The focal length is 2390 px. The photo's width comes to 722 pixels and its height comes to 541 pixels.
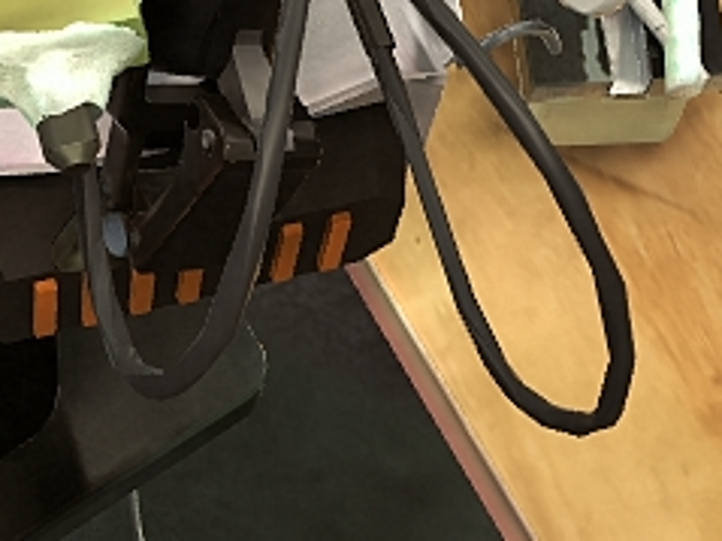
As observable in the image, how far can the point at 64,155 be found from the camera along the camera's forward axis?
0.463 meters

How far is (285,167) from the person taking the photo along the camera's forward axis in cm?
56.1

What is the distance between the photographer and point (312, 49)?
0.652 metres

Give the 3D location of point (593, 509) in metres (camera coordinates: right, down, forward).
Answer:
(0.076, 0.079, 0.800)

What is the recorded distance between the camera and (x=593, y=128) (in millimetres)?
844

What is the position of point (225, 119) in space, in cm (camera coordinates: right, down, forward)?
(-3.2, -3.5, 55.5)

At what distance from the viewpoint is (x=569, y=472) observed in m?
0.804

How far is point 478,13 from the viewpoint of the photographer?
87.9 cm

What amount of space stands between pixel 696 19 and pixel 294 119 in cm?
27.0

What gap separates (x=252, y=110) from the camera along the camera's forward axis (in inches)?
22.09

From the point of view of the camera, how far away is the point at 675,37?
79.5cm

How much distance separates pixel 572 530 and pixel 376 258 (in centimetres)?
11.6

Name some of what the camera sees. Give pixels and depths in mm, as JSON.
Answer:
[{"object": "white rope", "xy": [678, 37], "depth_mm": 795}]
